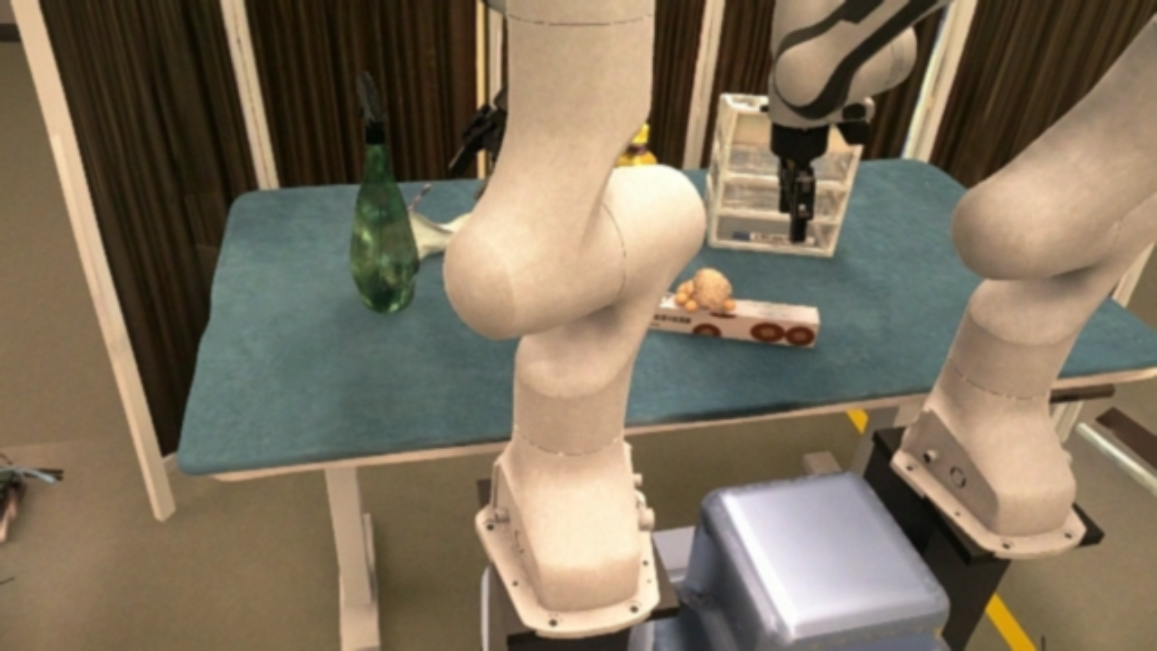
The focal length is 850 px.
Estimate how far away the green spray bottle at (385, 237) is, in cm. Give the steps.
True span ≈ 24.5 cm
Opposite edges: (385, 143), (385, 312)
Apparent span = 312 − 143 = 169 px
Depth = focal length × true span ÷ apparent span = 850 × 24.5 ÷ 169 = 123.2 cm
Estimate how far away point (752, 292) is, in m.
1.341
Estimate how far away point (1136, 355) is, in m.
1.261
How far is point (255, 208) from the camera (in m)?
1.463
